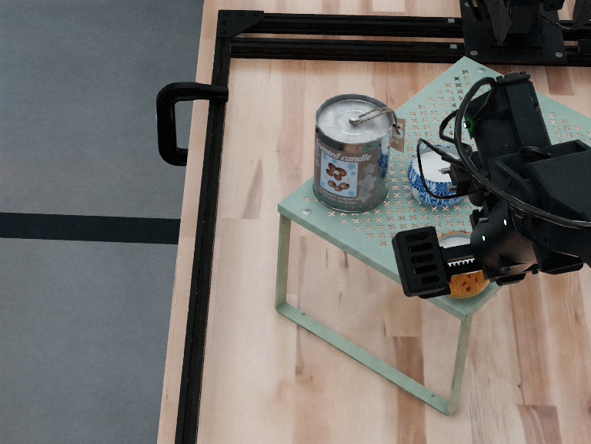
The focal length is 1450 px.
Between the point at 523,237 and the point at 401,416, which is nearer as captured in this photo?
the point at 523,237

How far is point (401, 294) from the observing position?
155.5cm

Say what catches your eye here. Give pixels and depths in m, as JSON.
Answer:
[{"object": "pale green shelf", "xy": [329, 230], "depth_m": 1.405}, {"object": "lidded metal candle tin", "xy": [345, 167], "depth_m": 1.382}]

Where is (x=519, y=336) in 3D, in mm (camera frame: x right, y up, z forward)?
(235, -120, 1513)

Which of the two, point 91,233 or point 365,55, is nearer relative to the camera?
point 365,55

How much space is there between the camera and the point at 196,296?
152.7 cm

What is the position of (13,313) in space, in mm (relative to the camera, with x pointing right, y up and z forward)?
(-513, -166, 2631)

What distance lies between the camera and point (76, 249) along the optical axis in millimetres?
2752

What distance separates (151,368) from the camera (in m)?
2.540

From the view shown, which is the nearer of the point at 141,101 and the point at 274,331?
the point at 274,331

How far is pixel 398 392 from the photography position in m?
1.456

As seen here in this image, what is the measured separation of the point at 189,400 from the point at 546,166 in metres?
0.520

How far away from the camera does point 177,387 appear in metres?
1.456

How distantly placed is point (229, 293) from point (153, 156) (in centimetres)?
143.0

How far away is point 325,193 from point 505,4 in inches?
14.19

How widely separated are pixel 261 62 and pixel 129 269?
956mm

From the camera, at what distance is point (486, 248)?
1180mm

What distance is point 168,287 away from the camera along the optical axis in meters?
2.682
